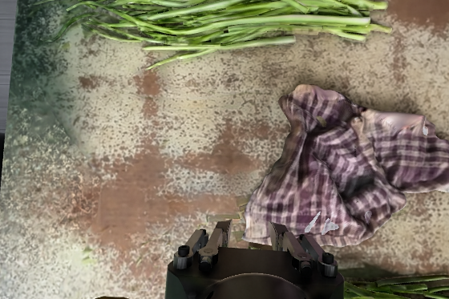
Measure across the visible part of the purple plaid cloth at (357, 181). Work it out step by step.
Physical size ~ 15.8 cm
Opposite edges: (340, 246), (378, 110)
Size in pixels = sqrt((378 - 340)**2 + (246 - 110)**2) = 141 px
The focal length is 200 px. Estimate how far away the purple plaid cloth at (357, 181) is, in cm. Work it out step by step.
Distance = focal length * physical size / size in pixels = 200 * 15.8 / 141 = 22.4 cm
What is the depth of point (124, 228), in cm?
23.4
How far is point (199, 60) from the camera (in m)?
0.247
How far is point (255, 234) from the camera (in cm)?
23.2
